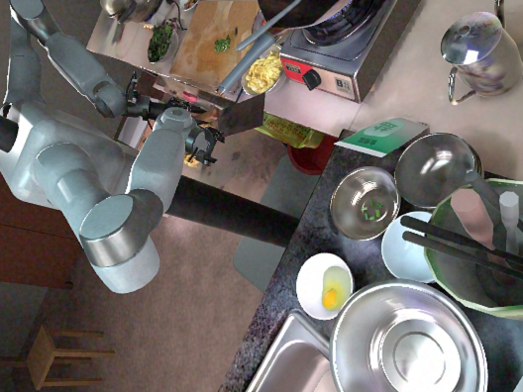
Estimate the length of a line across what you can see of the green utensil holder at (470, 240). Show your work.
Actual span ~ 18.7 cm
Edge pixels: (470, 171), (470, 307)
Span in the image = 307 - 171 = 136 px
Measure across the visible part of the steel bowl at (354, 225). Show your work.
Actual span ~ 16.5 cm
Edge pixels: (338, 230), (392, 176)
Span in the image = sqrt((392 - 338)**2 + (230 - 176)**2) = 76 px
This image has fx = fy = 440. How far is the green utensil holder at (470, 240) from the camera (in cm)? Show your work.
Depth = focal length * actual span / span in the image = 440 * 18.7 / 136 = 60.5 cm
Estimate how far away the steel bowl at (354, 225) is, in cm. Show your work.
Depth = focal length * actual span / span in the image = 440 * 16.5 / 76 = 95.5 cm
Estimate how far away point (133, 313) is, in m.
2.913
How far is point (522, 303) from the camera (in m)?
0.741
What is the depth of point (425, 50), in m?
1.024
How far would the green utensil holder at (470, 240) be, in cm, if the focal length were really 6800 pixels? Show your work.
Depth = focal length * actual span / span in the image = 6800 * 18.7 / 136 = 935.0 cm
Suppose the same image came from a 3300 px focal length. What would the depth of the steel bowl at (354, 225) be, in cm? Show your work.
Depth = focal length * actual span / span in the image = 3300 * 16.5 / 76 = 716.4 cm
